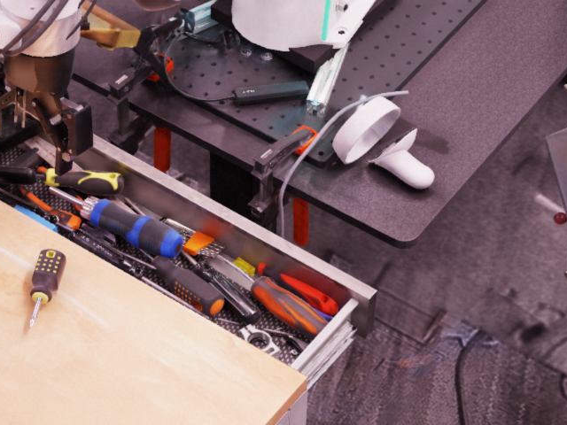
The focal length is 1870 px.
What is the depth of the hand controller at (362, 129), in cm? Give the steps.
Physical size ~ 9.3 cm
Edges: (337, 155), (391, 101)
Size in the image = sqrt((391 - 337)**2 + (155 - 101)**2) = 76 px
Depth = focal length * physical size / size in the image = 1870 * 9.3 / 76 = 228.8 cm
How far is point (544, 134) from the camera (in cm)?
345.3
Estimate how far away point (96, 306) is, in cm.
200.0
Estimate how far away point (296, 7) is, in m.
2.350
